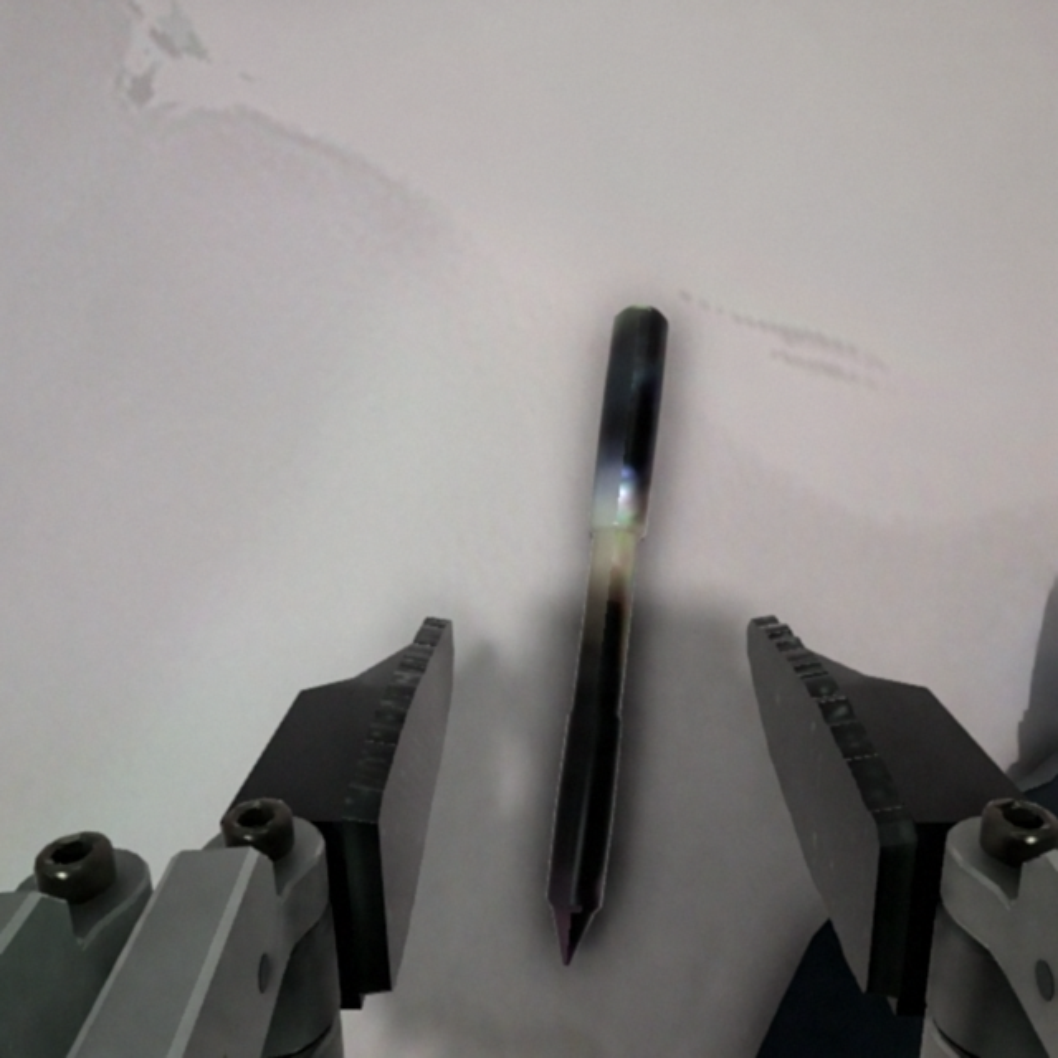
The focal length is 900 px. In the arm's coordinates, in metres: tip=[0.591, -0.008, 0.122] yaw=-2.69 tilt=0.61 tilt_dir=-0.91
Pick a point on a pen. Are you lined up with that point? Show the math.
Pen: at (590, 810)
Where the gripper would land if it went straight down: (621, 693)
Error right in the image: about -0.007 m
Error up in the image: about -0.023 m
Image right, in the arm's axes = (cos(yaw), sin(yaw)) = (cos(-2.69), sin(-2.69)) = (-0.900, -0.436)
Image up, in the arm's axes = (-sin(yaw), cos(yaw)) = (0.436, -0.900)
Move = error right * image right + error up * image up = -0.007 * (-0.900, -0.436) + (-0.023) * (0.436, -0.900) = (-0.004, 0.024) m
Target = tip + move = (0.591, -0.008) + (-0.004, 0.024) = (0.587, 0.016) m
Length of the move = sqrt((-0.004)^2 + 0.024^2) = 0.024 m
Lined up (within 0.02 m)? 0.024 >= 0.02, so no
